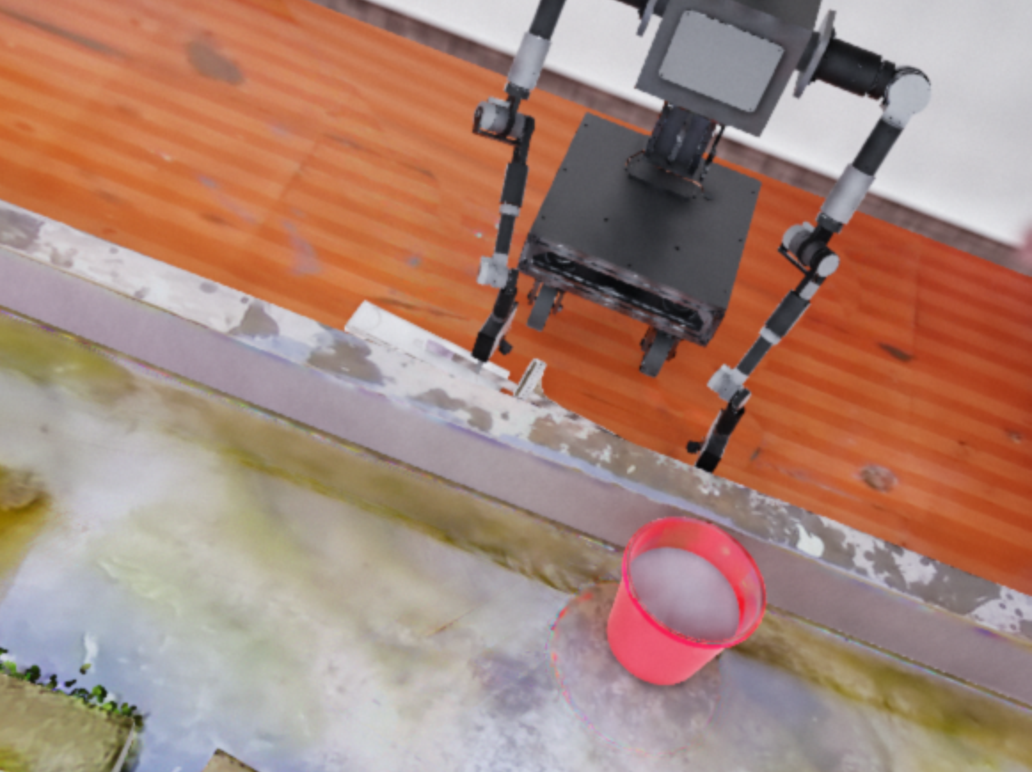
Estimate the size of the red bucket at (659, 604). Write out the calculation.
Actual span ≈ 35.3 cm
Opposite edges: (608, 640), (744, 548)
Span in pixels = √((744 - 608)² + (640 - 548)²) = 164 px
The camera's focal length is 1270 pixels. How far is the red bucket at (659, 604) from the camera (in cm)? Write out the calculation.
Depth = focal length × actual span / span in pixels = 1270 × 35.3 / 164 = 273.4 cm
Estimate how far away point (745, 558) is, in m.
2.703
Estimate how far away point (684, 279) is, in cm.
304.6
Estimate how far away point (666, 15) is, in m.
2.677
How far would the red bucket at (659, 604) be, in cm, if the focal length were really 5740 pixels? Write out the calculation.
Depth = focal length × actual span / span in pixels = 5740 × 35.3 / 164 = 1235.5 cm
